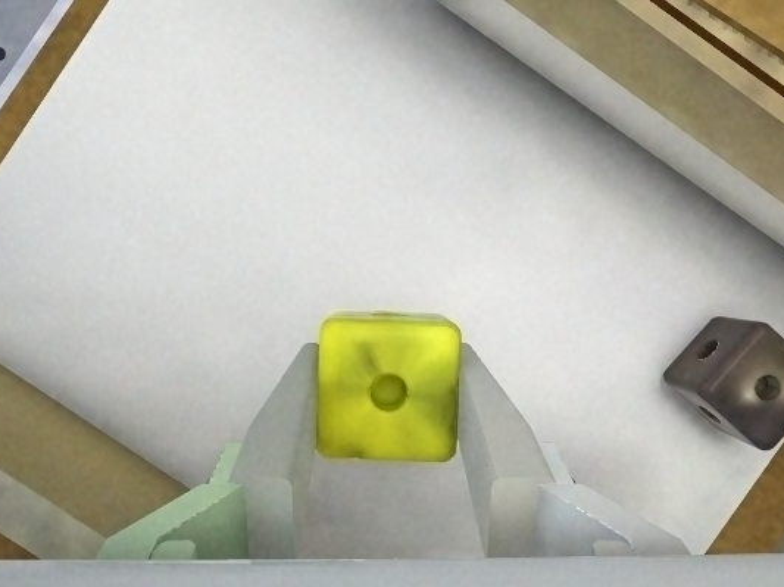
What distance separates the dark block near column 736, row 377 from the camera?
Approx. 232 mm
how much do i slide the jaws over and up or down so they're lined up on the dark block near column 736, row 377
Right by 123 mm and down by 21 mm
